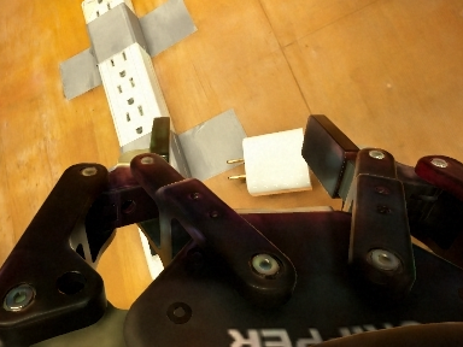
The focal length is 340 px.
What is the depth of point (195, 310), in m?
0.068
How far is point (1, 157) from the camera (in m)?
0.375
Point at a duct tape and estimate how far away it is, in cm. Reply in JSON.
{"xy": [127, 30], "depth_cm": 30.2}
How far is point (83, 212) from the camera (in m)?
0.094
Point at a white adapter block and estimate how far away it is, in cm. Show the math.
Location: (263, 159)
Opposite edges: (262, 135), (271, 193)
Span in the image = sqrt((271 - 262)^2 + (193 - 135)^2) = 59 px
True span ≈ 4.2 cm
Distance from the camera = focal length * true span / span in the image = 340 * 4.2 / 59 = 24.2 cm
